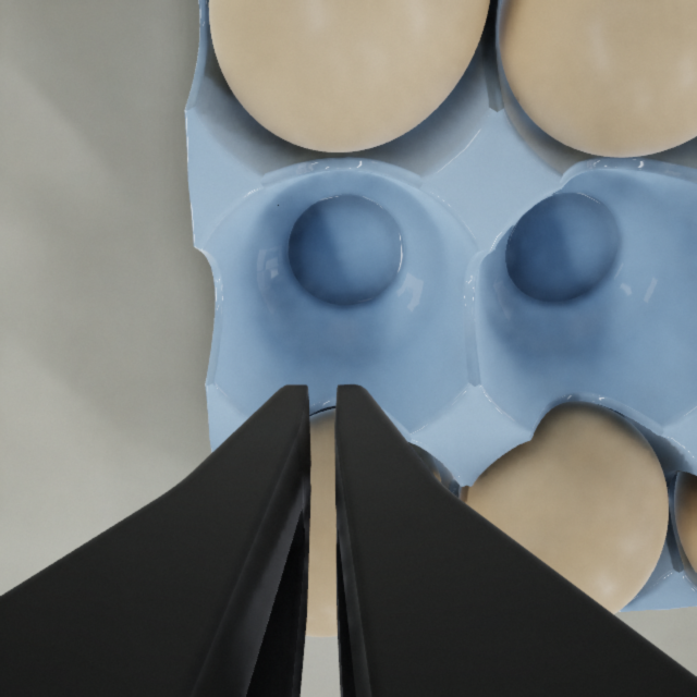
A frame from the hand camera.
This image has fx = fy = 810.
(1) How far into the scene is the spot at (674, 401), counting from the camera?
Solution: 153 mm
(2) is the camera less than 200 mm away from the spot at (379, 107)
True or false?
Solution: True
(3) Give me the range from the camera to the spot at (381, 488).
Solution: 59 mm
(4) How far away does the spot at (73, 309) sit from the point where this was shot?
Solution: 171 mm
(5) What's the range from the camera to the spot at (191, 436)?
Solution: 187 mm
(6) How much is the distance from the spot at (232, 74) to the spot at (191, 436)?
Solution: 93 mm
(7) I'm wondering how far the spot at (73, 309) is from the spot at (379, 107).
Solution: 89 mm
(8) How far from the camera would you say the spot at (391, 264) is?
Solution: 170 mm
